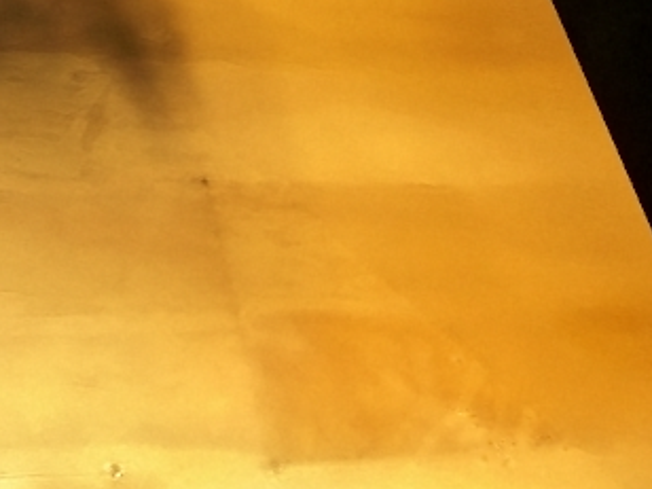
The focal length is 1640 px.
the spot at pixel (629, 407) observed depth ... 74.1cm
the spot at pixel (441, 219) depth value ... 78.2cm
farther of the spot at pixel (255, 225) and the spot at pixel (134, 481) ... The spot at pixel (255, 225)
